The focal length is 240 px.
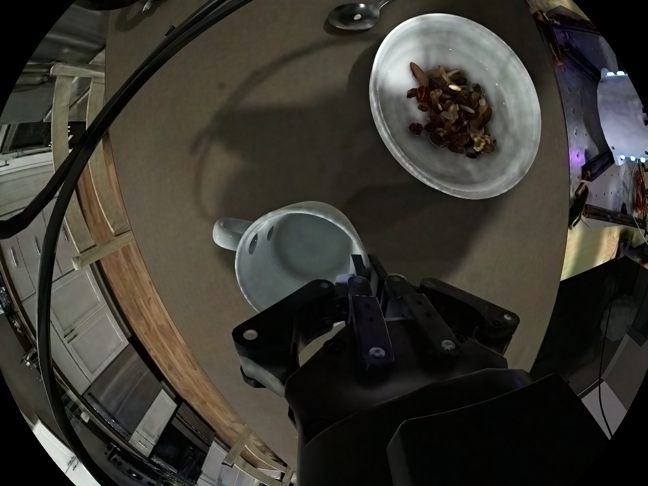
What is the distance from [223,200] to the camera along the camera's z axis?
251 millimetres

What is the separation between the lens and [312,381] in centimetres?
6.5

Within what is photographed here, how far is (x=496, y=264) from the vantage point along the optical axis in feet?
0.825

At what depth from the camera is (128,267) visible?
4.646 ft

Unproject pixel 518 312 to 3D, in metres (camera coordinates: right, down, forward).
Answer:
(0.302, 0.108, 0.274)

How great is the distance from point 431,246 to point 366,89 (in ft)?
0.598

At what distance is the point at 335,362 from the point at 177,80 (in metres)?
0.326

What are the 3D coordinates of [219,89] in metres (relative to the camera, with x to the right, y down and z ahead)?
(-0.115, -0.169, 0.209)

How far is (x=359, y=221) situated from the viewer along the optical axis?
24.9 cm

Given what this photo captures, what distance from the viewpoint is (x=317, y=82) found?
0.668ft

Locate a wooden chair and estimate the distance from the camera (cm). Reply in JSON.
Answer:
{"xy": [73, 226], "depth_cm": 29.1}

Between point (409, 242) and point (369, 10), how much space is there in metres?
0.265

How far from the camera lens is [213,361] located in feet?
1.130

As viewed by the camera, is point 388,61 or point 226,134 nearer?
point 388,61

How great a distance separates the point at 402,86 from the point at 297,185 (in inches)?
5.72

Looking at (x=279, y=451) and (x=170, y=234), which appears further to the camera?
(x=279, y=451)

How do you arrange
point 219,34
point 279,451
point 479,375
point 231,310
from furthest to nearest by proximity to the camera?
point 279,451 > point 231,310 > point 219,34 > point 479,375

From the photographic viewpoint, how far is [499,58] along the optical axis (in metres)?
0.132
